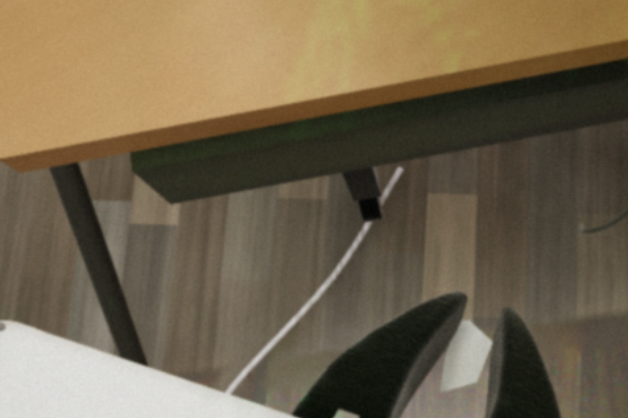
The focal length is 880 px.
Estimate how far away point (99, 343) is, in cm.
115.5
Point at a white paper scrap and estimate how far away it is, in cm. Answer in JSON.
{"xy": [469, 335], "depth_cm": 27.4}
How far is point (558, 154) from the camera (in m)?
1.172
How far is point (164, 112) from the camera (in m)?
0.376
